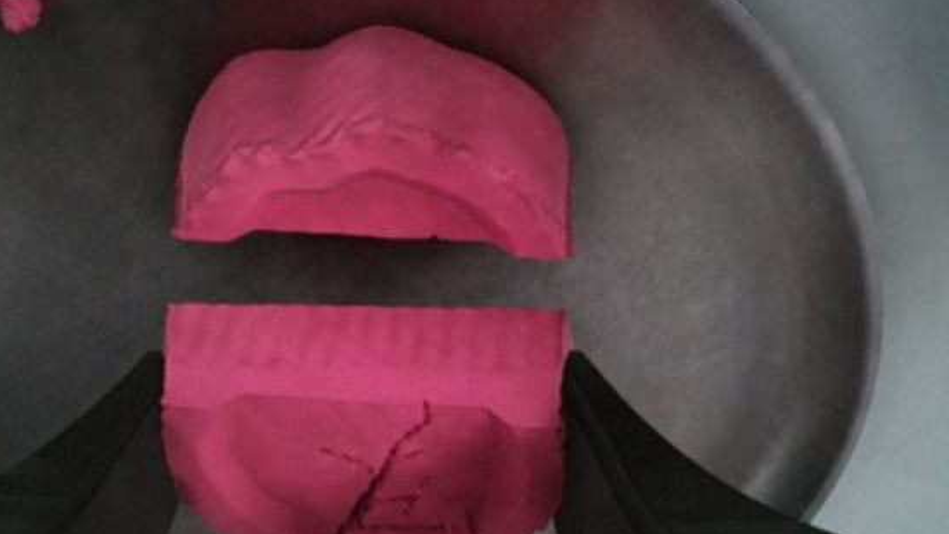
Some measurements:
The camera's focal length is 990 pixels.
Input: Can you estimate how wide the pink dough at (403, 142) actually is (centimeters)?
Output: Around 3.3 centimeters
Input: Roughly how long would you say the pink dough at (403, 142) is (centimeters)?
Output: Around 6.3 centimeters
